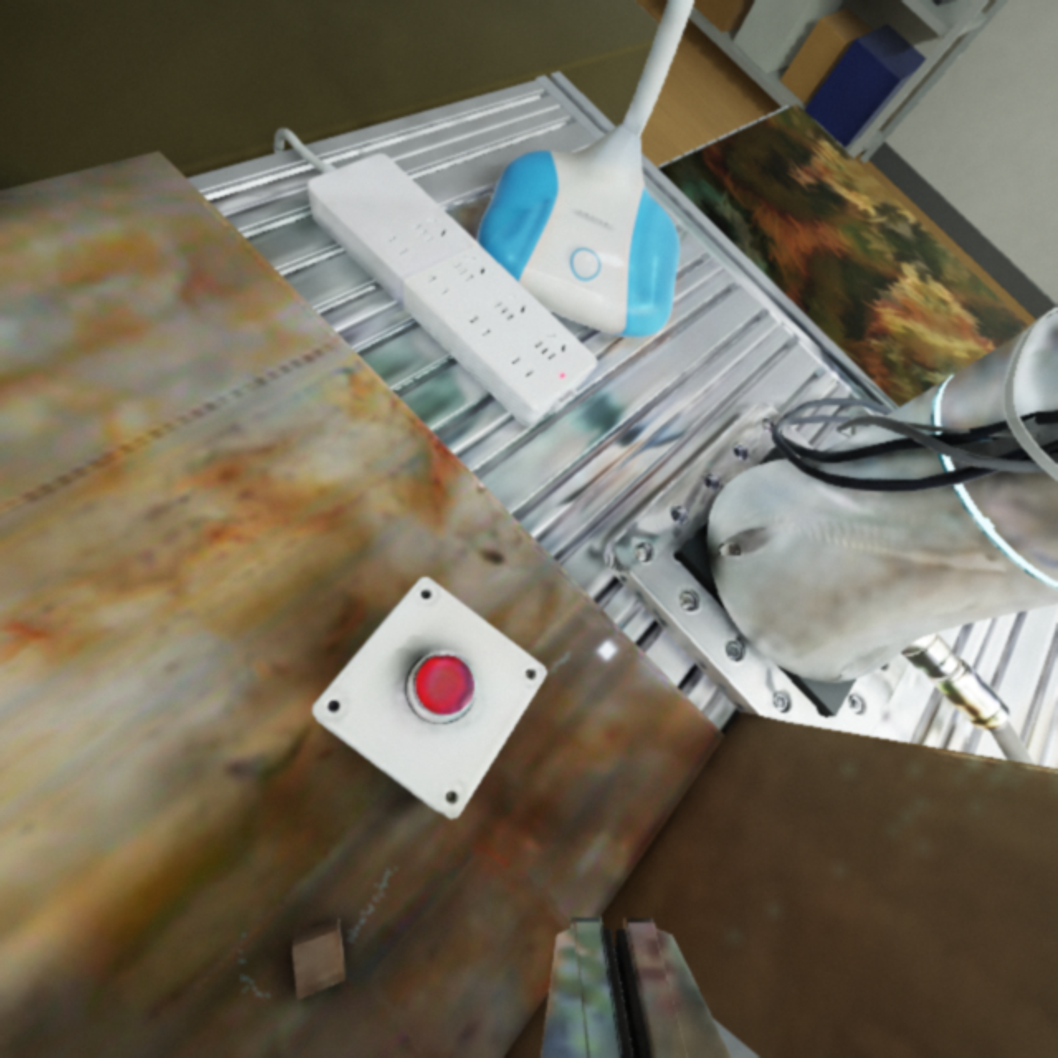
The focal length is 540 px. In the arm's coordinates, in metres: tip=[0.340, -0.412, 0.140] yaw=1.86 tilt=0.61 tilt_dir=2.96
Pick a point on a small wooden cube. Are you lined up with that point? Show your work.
Small wooden cube: at (314, 951)
Spot straight below the gripper: (430, 821)
Error right in the picture ≈ -0.050 m
Error up in the picture ≈ -0.047 m
Picture right, in the arm's axes = (cos(yaw), sin(yaw)) = (cos(1.86), sin(1.86)) = (-0.285, 0.958)
Picture up, in the arm's axes = (-sin(yaw), cos(yaw)) = (-0.958, -0.285)
Move = error right × picture right + error up × picture up = -0.050 × (-0.285, 0.958) + (-0.047) × (-0.958, -0.285) = (0.059, -0.035) m
Goal = tip + move = (0.340, -0.412) + (0.059, -0.035) = (0.399, -0.447) m
Length of the move = √(0.059² + (-0.035)²) = 0.069 m
Lined up (within 0.02 m)? 0.069 ≥ 0.02, so no
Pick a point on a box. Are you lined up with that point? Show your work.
Box: at (424, 700)
Spot straight below the gripper: (430, 821)
Error right in the picture ≈ -0.021 m
Error up in the picture ≈ 0.053 m
Picture right, in the arm's axes = (cos(yaw), sin(yaw)) = (cos(1.86), sin(1.86)) = (-0.285, 0.958)
Picture up, in the arm's axes = (-sin(yaw), cos(yaw)) = (-0.958, -0.285)
Move = error right × picture right + error up × picture up = -0.021 × (-0.285, 0.958) + 0.053 × (-0.958, -0.285) = (-0.045, -0.035) m
Goal = tip + move = (0.340, -0.412) + (-0.045, -0.035) = (0.295, -0.447) m
Length of the move = √((-0.045)² + (-0.035)²) = 0.057 m
Lined up (within 0.02 m)? 0.057 ≥ 0.02, so no
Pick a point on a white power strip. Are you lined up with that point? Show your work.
White power strip: at (414, 245)
Spot straight below the gripper: (430, 821)
Error right in the picture ≈ -0.042 m
Error up in the picture ≈ 0.370 m
Picture right, in the arm's axes = (cos(yaw), sin(yaw)) = (cos(1.86), sin(1.86)) = (-0.285, 0.958)
Picture up, in the arm's axes = (-sin(yaw), cos(yaw)) = (-0.958, -0.285)
Move = error right × picture right + error up × picture up = -0.042 × (-0.285, 0.958) + 0.370 × (-0.958, -0.285) = (-0.342, -0.146) m
Goal = tip + move = (0.340, -0.412) + (-0.342, -0.146) = (-0.002, -0.558) m
Length of the move = √((-0.342)² + (-0.146)²) = 0.372 m
Lined up (within 0.02 m)? 0.372 ≥ 0.02, so no
